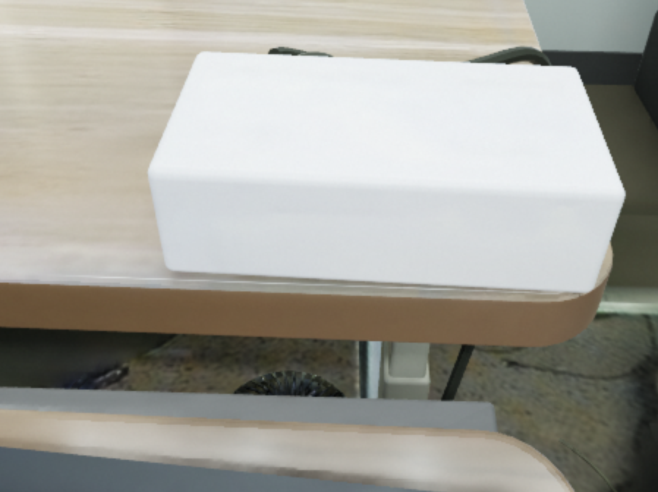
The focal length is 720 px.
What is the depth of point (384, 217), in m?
0.213
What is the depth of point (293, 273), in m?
0.230
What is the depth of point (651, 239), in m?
1.514
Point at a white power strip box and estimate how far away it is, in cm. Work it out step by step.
Location: (550, 192)
Edge pixels: (154, 157), (621, 182)
Apparent span = sqrt((621 - 154)**2 + (182 - 157)**2) = 468 px
Real span ~ 13.6 cm
Depth = focal length * real span / apparent span = 720 * 13.6 / 468 = 20.9 cm
